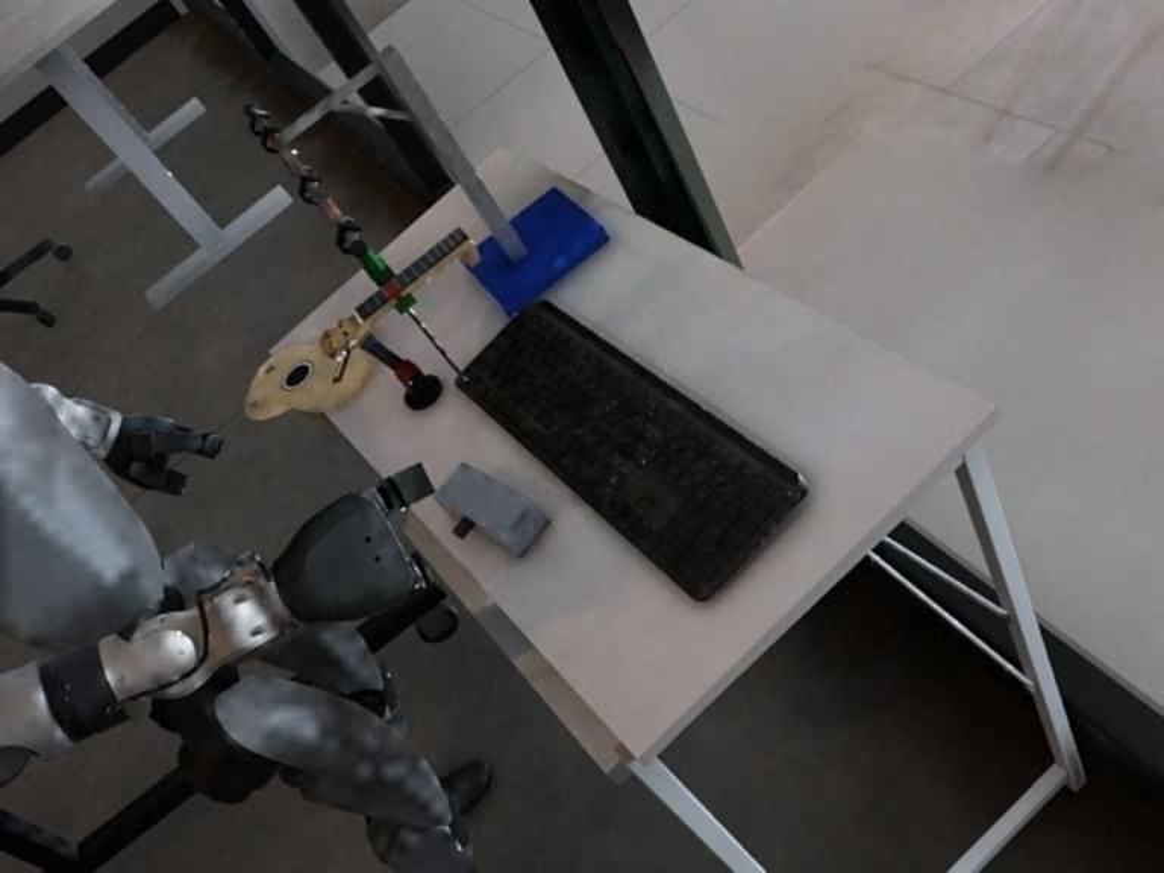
Check whether the black keyboard measures more than 100 millimetres from side to side.
Yes
whats closer to the camera the soundboard or the case
Reply in plain English.
The nearer one is the case.
What's the camera depth reading for the black keyboard? Give it in millimeters. Reply in plain English.
Its depth is about 983 millimetres.
